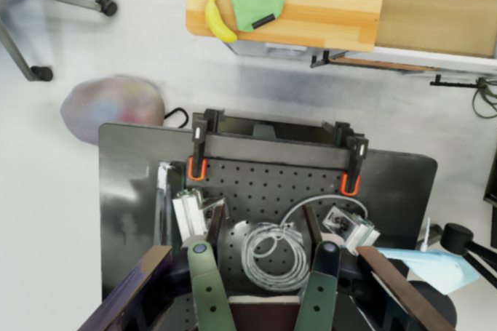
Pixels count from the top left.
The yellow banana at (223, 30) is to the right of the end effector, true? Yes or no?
No
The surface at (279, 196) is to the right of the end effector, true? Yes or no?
Yes
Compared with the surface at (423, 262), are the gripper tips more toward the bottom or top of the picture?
The gripper tips are closer to the top edge than the surface at (423, 262).
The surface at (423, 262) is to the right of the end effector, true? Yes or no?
Yes
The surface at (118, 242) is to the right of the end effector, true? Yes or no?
No
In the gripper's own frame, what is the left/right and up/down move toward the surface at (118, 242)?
Shift 274 mm to the left and 234 mm down.
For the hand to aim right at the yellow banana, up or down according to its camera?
It's up.
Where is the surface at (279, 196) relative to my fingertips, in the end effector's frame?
The TCP reaches the surface at (279, 196) after a tool-frame translation of 30 mm to the right, 134 mm down and 257 mm forward.
